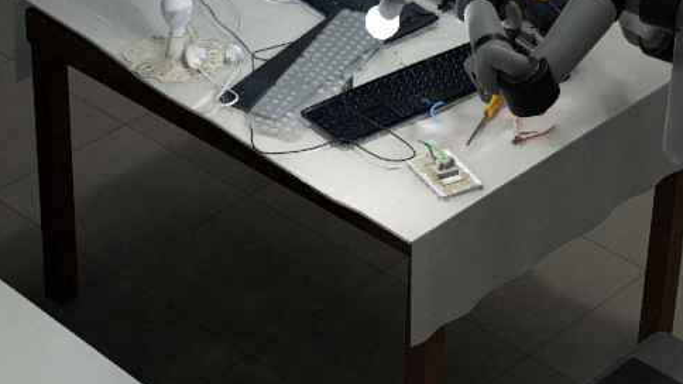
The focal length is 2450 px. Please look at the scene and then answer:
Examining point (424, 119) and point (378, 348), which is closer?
point (424, 119)

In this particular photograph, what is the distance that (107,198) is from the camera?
5.496m

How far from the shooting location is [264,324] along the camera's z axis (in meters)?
5.133

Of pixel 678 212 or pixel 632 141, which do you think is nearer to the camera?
pixel 632 141

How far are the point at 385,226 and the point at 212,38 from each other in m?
0.682

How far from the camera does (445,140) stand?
4.380 m

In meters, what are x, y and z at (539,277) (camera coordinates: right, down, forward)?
(0.429, 0.185, 5.286)

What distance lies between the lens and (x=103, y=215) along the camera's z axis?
5442 millimetres

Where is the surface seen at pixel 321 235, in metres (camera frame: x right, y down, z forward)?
(-0.045, 0.095, 5.398)

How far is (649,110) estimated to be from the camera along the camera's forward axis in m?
4.546

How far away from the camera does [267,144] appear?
4.356 metres

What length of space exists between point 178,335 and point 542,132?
1.071m

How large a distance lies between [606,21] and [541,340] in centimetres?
134.7

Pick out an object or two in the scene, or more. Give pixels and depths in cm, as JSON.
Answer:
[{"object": "black keyboard shell", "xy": [373, 100], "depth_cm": 445.6}, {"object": "beige perforated mat", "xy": [140, 60], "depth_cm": 457.4}, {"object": "translucent keyboard membrane", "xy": [301, 84], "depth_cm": 449.0}]

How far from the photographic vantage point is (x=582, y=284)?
5.269 meters

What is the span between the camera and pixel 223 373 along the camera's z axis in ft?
16.391

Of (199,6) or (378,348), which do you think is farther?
(378,348)

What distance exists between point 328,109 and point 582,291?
3.449 ft
